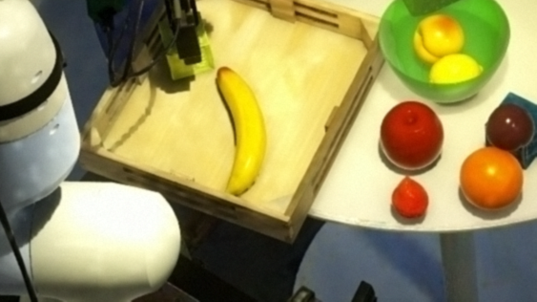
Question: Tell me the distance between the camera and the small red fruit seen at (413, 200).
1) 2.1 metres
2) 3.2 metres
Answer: 1

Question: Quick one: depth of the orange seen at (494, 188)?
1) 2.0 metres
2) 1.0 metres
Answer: 1

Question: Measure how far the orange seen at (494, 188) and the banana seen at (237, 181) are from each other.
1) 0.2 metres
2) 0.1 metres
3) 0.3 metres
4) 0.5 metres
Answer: 3

